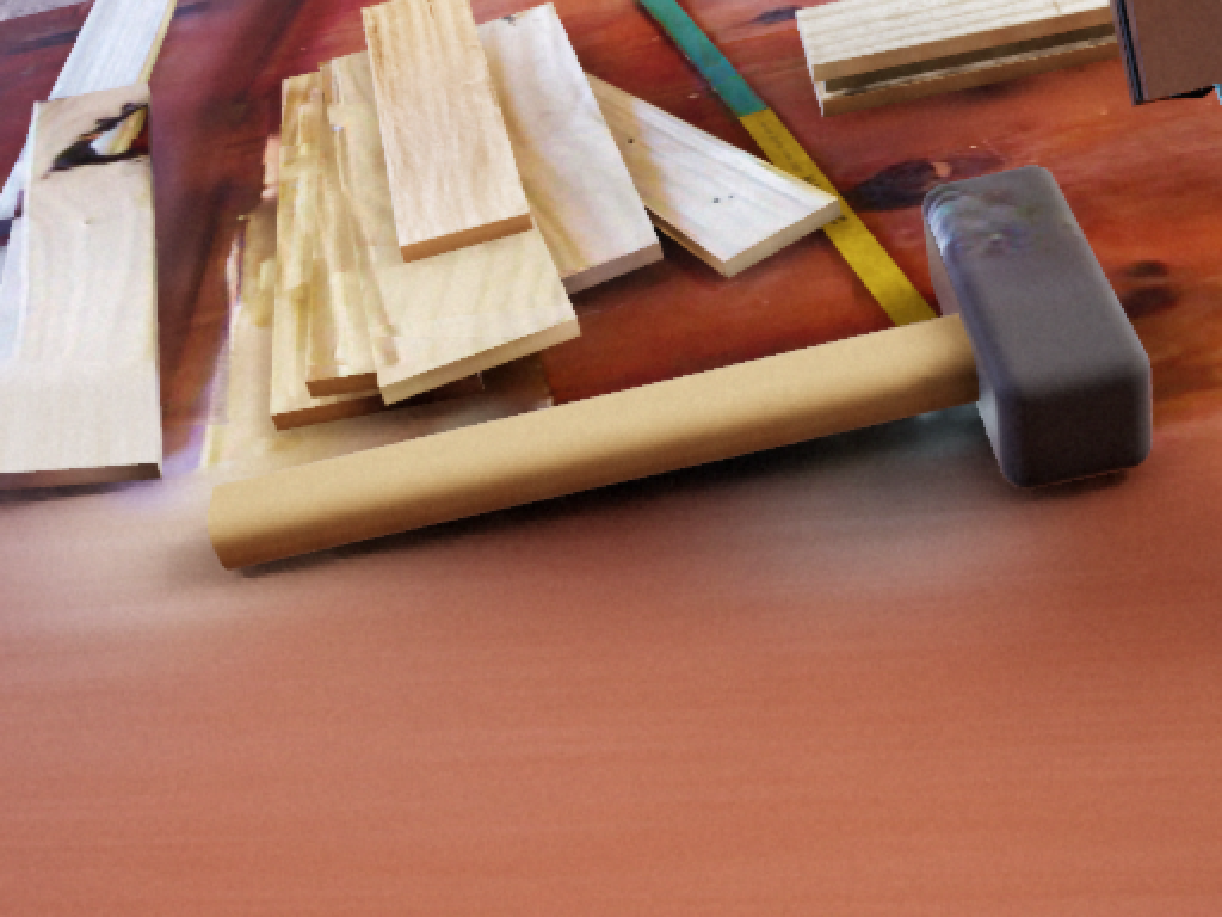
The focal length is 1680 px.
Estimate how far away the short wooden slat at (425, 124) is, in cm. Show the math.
Physical size ~ 4.5 cm
Endpoints: (382, 136), (498, 105)
Size in the image = sqrt((498 - 382)**2 + (136 - 105)**2) = 120 px
Depth = focal length * physical size / size in the image = 1680 * 4.5 / 120 = 63.0 cm
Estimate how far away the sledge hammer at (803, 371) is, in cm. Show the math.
Physical size ~ 25.9 cm
Endpoints: (212, 490), (1123, 308)
Size in the image = sqrt((1123 - 212)**2 + (490 - 308)**2) = 929 px
Depth = focal length * physical size / size in the image = 1680 * 25.9 / 929 = 46.8 cm
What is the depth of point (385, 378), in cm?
51.4
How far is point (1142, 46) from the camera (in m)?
0.514
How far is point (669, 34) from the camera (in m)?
0.700
